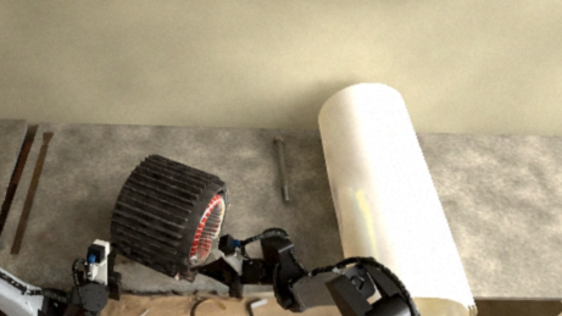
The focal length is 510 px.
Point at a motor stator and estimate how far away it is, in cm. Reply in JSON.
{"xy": [162, 203], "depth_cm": 112.8}
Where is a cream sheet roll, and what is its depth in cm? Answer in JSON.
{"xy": [371, 125], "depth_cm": 130.0}
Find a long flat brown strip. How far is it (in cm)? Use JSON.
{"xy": [43, 149], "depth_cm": 157.1}
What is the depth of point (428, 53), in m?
1.417
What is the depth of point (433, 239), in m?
1.072
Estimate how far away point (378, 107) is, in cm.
133.5
